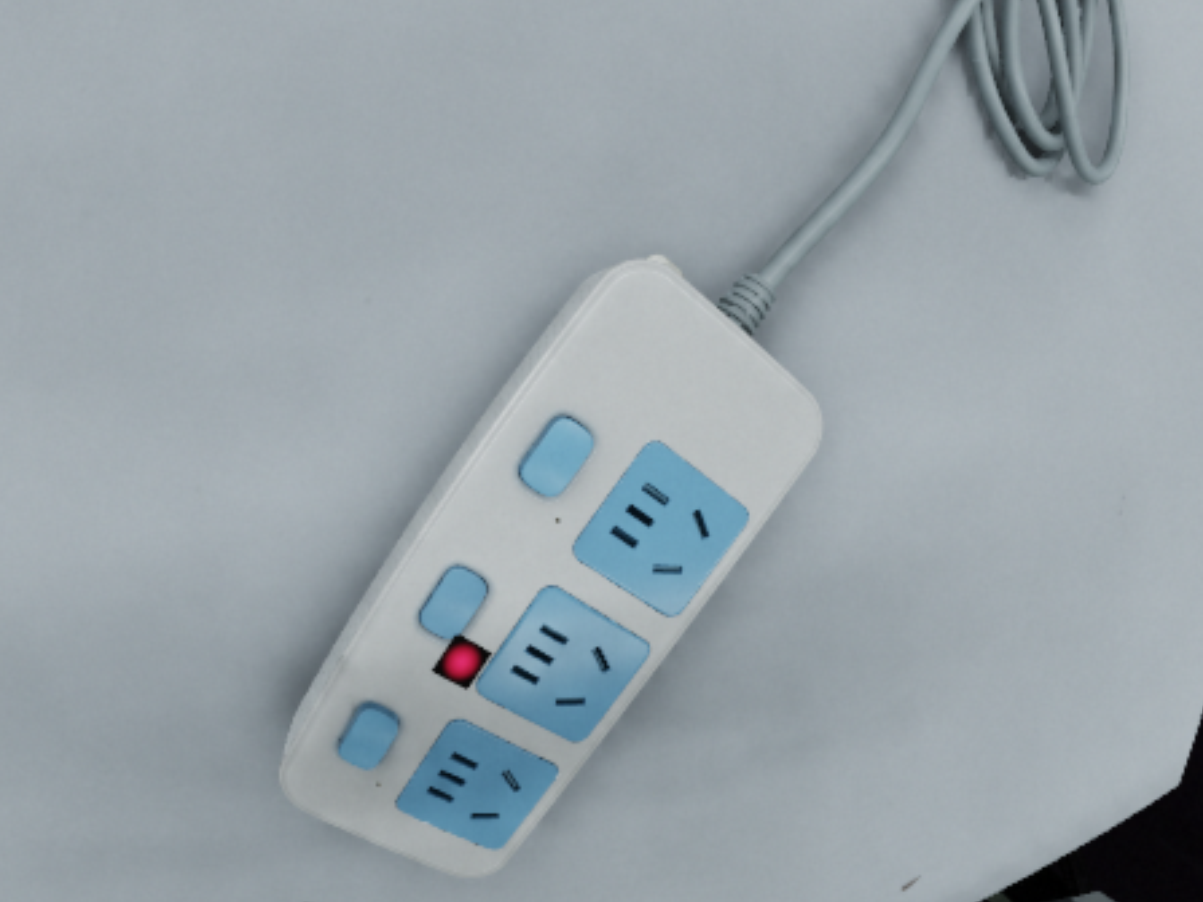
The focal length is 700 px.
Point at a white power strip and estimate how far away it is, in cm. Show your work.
Pixel: (653, 468)
Edges: (440, 477), (671, 647)
Apparent size = √((671 − 440)² + (647 − 477)²) = 287 px
Physical size ≈ 7.2 cm
Depth = focal length × physical size ÷ apparent size = 700 × 7.2 ÷ 287 = 17.6 cm
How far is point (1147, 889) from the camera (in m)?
1.186
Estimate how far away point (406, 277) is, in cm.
16.0
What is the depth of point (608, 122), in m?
0.162
